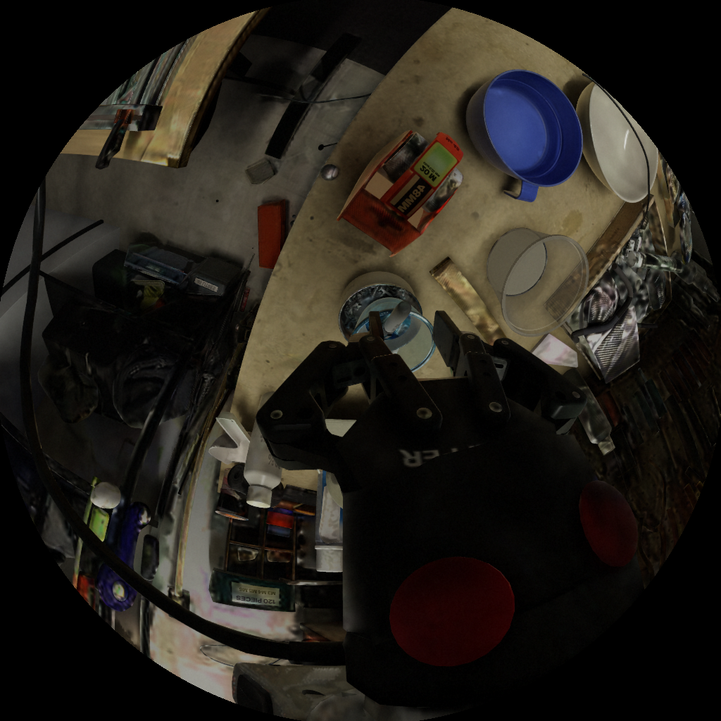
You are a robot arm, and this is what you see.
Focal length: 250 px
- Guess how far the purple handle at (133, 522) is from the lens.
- approx. 11.7 inches
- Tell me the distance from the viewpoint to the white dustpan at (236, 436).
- approx. 15.0 inches
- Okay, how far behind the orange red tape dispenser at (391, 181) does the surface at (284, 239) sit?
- approx. 34.9 inches
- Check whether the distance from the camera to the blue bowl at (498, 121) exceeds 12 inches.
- no
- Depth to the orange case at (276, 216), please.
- approx. 35.3 inches
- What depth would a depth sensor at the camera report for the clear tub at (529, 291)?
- approx. 10.1 inches
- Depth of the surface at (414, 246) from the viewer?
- approx. 9.0 inches
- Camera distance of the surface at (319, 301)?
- approx. 10.6 inches
